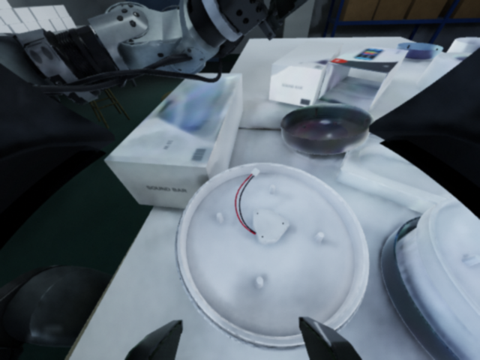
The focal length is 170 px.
- What do the fingertips have to move, sideways, up/down and forward/back, to reach pixel (471, 252)? Answer in a sentence.
- Along the gripper's own axes, pixel (471, 252) is offset from the fingertips by 21.2 cm to the right, 0.8 cm up and 7.3 cm forward.
- my fingertips and pixel (451, 257), less than 13 cm apart? Return a boolean.
- False
- How far forward until the jaws are level with pixel (341, 169)? Answer in a sentence.
- The fingertips would draw level with pixel (341, 169) after a forward move of 20.7 cm.
- The gripper should point straight at pixel (341, 169). How far must it move in each in-plane direction? Answer in a sentence.
- Aiming the tool tip at pixel (341, 169) without moving forward requires 17.3 cm to the right and 9.6 cm up.
